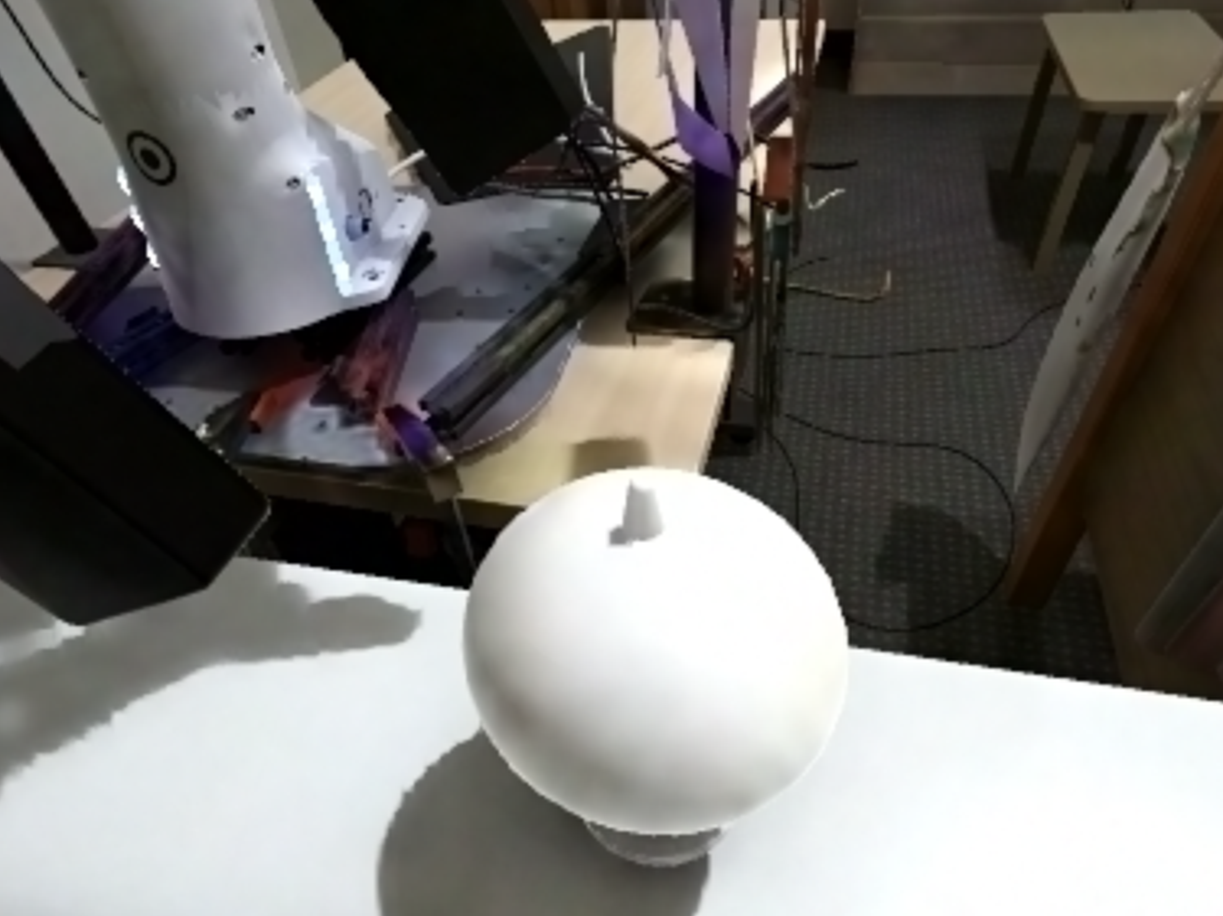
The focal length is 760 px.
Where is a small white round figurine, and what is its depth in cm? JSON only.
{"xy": [676, 679], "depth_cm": 7.6}
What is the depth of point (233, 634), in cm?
15.8
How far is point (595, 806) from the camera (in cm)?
8.3
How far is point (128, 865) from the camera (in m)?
0.125
